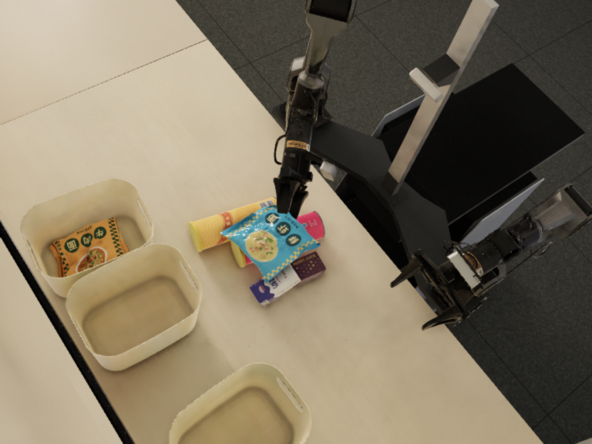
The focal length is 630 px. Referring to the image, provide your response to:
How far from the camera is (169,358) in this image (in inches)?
51.78

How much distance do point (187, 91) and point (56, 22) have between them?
0.409 metres

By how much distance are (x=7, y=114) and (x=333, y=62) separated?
1.591 metres

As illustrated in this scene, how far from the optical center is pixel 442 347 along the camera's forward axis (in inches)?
55.96

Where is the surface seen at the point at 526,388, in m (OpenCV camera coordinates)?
(0.805, 0.580, 2.208)

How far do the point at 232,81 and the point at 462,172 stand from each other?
2.154ft

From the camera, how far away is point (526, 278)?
2.419 m

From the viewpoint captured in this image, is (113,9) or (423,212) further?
(113,9)

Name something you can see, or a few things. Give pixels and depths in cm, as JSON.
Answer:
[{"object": "blue instant noodle bag", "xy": [272, 230], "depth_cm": 135.4}, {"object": "white bin", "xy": [138, 301], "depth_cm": 135.9}]

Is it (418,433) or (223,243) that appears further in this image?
(223,243)

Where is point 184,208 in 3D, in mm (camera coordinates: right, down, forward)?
(-262, -32, 1488)

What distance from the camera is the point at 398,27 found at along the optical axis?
296.5cm

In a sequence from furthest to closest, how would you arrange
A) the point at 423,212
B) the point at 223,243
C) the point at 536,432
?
the point at 536,432 → the point at 423,212 → the point at 223,243

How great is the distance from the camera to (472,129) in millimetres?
1738

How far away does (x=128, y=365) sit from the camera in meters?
1.271

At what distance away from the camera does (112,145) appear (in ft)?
5.052

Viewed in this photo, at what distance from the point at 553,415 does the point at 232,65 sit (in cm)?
184.2

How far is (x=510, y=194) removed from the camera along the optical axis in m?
1.670
